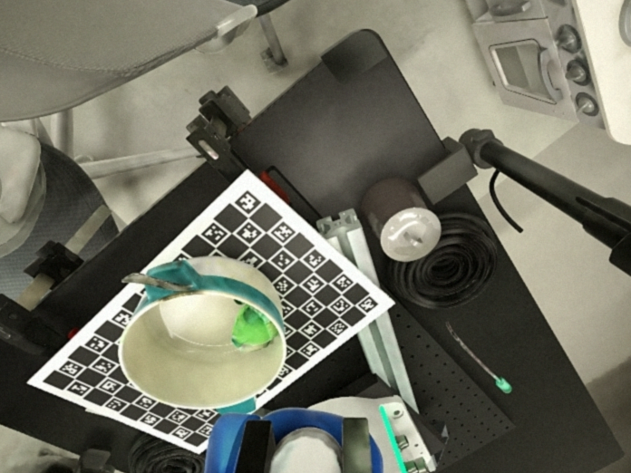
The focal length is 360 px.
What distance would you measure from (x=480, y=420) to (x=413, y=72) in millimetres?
918

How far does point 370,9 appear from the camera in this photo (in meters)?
0.95

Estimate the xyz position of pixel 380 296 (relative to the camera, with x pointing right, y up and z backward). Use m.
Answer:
(0.066, -0.059, -0.362)

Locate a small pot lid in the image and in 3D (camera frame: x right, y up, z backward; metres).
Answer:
(412, 242), at (0.084, -0.004, -0.303)

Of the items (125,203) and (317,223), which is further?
(125,203)

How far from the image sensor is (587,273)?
5.020ft

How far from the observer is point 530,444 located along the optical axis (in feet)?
2.19

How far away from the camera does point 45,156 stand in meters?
0.55

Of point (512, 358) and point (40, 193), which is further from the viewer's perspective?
point (512, 358)

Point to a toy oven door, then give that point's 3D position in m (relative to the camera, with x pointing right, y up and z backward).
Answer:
(529,85), at (0.549, 0.389, -0.883)

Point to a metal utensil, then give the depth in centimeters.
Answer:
(137, 275), 22.8 centimeters

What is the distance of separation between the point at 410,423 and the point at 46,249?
1.556 feet

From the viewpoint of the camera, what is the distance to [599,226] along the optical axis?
0.667 feet

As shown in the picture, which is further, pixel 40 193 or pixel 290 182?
pixel 40 193

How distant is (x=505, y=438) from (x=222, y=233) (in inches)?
25.64

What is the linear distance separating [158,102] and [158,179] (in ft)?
0.75

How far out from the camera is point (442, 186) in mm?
349

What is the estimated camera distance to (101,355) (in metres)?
0.35

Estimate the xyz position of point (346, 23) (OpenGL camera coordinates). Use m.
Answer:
(0.089, 0.588, -0.966)

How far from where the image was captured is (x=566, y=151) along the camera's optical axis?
1.23m
